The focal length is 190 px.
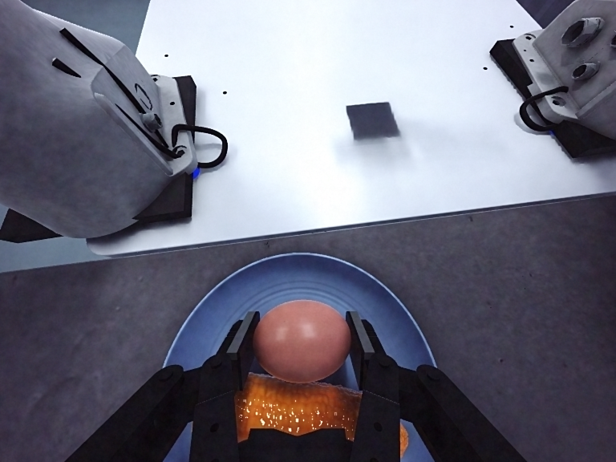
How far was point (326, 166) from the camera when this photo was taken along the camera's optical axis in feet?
0.745

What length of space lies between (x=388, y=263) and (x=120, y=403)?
25.5 centimetres

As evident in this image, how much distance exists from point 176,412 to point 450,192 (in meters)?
0.276

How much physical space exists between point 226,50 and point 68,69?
250 millimetres

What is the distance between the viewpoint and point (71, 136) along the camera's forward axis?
132 mm

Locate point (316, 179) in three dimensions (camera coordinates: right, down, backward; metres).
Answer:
(0.010, -0.059, -0.221)

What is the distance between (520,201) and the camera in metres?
0.211

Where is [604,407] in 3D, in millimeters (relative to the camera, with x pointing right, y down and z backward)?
(234, 139, -153)

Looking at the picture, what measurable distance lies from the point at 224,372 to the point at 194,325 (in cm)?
9.1

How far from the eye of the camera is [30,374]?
0.161 m

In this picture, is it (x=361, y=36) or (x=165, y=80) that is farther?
(x=361, y=36)

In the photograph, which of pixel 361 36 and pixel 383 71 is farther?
pixel 361 36

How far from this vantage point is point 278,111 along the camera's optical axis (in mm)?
258

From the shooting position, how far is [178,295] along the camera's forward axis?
18.3cm

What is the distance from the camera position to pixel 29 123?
0.116 metres

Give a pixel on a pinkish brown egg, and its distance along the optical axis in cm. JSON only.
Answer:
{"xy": [301, 354], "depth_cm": 9.7}

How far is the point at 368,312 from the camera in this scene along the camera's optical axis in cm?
17.0

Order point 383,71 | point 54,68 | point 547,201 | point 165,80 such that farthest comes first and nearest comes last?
point 383,71 → point 165,80 → point 547,201 → point 54,68
